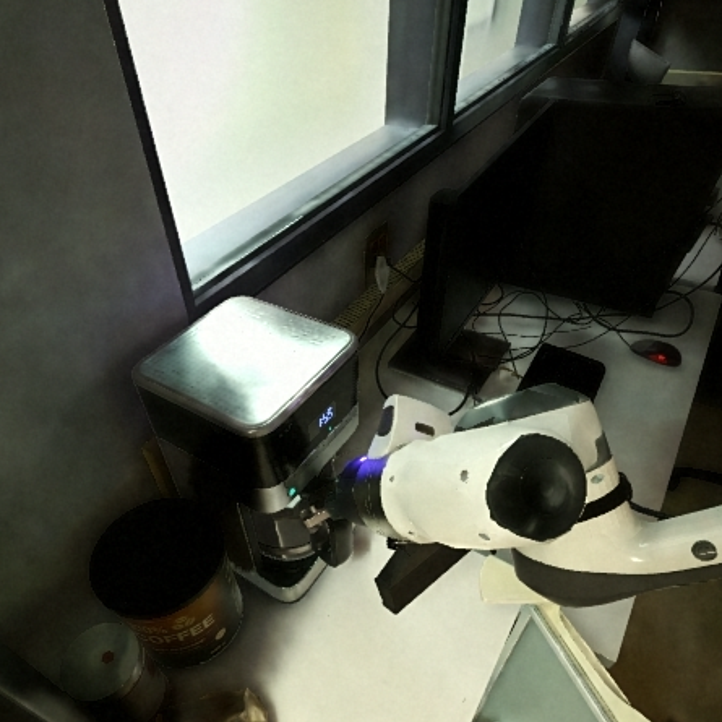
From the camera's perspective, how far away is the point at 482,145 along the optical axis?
6.086 feet

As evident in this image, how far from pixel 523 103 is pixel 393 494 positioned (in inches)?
51.36

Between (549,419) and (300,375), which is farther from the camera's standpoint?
(300,375)

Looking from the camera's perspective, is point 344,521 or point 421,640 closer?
point 344,521

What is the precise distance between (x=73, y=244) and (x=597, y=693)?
812 mm

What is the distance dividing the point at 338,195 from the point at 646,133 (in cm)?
73.3

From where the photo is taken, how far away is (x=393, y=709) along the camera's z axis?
0.588 m

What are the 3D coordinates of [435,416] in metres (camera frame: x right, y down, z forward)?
(0.068, 0.057, 0.489)

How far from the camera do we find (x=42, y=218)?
0.485 m

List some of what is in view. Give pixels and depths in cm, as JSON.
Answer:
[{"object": "coffee canister", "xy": [164, 545], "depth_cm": 58.4}, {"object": "small jar", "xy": [119, 688], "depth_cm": 47.0}, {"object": "computer monitor", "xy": [482, 240], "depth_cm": 109.3}]

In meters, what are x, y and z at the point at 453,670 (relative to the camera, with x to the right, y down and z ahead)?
(0.121, 0.412, 0.631)

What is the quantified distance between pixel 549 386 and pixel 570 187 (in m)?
1.202

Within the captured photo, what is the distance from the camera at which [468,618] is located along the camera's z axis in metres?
0.690

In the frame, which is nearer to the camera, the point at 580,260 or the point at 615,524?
the point at 615,524

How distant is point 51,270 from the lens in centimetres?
50.3

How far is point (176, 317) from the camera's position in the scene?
67.4 centimetres

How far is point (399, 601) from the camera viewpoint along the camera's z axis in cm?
45.3

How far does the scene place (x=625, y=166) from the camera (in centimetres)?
139.2
